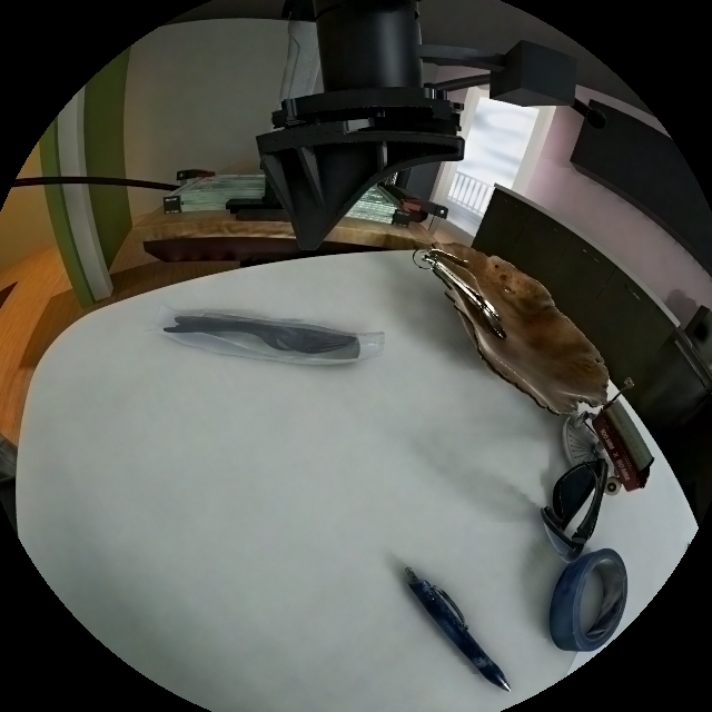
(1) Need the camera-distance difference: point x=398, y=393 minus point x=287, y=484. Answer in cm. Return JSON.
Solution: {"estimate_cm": 6.8}
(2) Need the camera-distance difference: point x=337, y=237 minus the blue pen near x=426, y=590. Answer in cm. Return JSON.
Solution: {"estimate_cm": 33.6}
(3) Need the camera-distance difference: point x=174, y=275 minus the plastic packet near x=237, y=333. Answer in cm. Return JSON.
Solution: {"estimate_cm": 125.6}
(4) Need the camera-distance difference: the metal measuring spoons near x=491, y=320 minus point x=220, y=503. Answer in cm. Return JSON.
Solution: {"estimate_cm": 16.6}
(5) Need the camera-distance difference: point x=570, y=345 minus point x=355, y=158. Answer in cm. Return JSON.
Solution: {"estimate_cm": 16.6}
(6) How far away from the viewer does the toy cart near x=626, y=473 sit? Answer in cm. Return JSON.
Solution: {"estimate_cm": 13.8}
